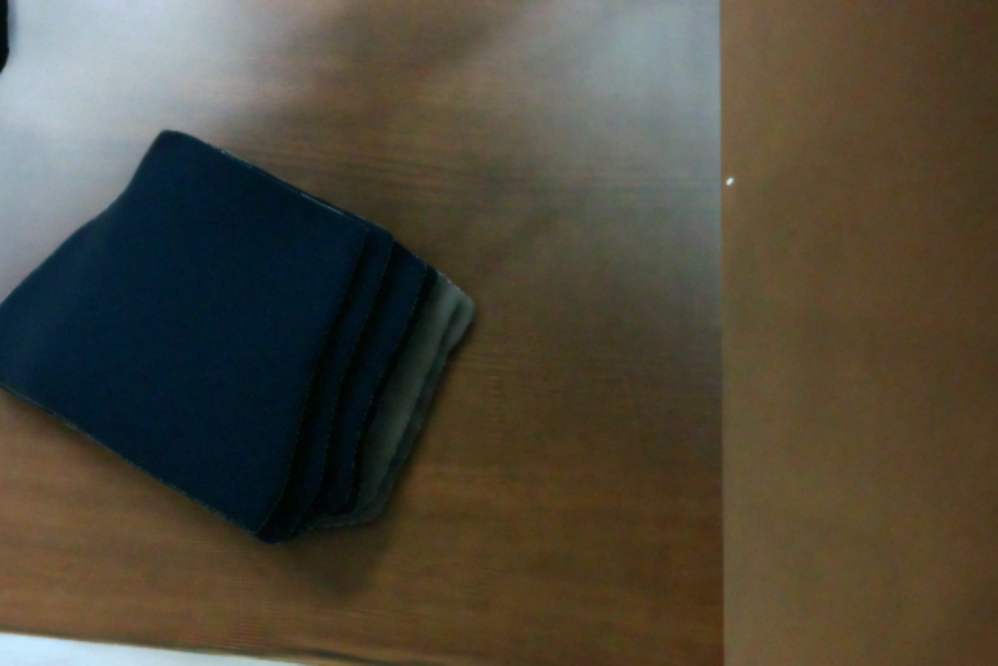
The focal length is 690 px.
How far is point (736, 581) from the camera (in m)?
0.523
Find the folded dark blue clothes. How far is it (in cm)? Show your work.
Location: (162, 295)
Edge pixels: (69, 236), (375, 415)
Size in the image = sqrt((375 - 69)^2 + (415 - 236)^2) = 355 px
Physical size: about 28.7 cm
Distance from the camera = focal length * physical size / size in the image = 690 * 28.7 / 355 = 55.8 cm
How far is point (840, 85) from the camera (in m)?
0.441
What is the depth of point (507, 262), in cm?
60.7
